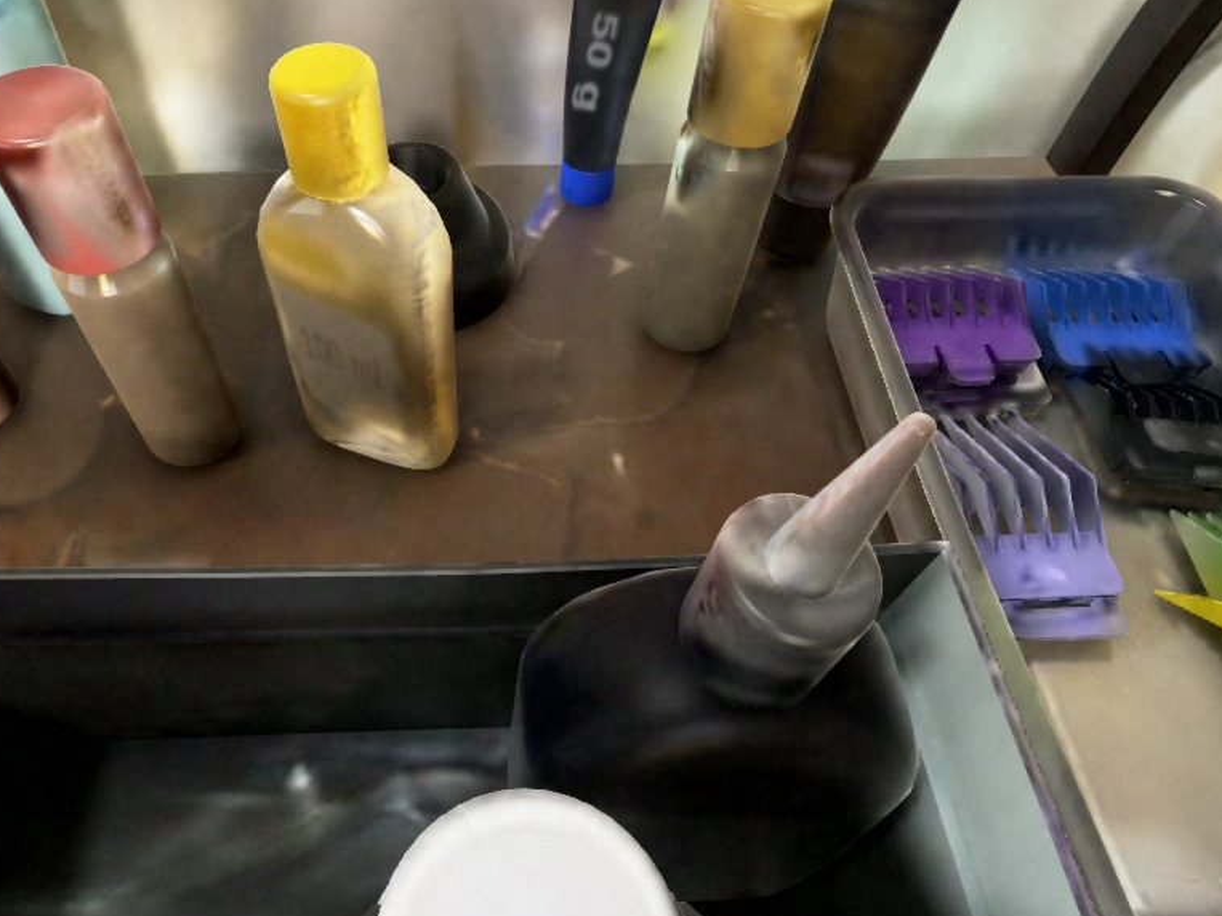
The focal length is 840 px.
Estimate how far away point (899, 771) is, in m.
0.133
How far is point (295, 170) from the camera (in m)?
0.190
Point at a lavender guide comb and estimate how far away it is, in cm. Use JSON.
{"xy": [1053, 566], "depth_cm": 22.7}
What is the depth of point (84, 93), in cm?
18.6
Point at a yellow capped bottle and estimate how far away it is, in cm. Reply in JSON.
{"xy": [386, 393], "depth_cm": 24.5}
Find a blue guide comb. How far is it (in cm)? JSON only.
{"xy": [1145, 297], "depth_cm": 28.7}
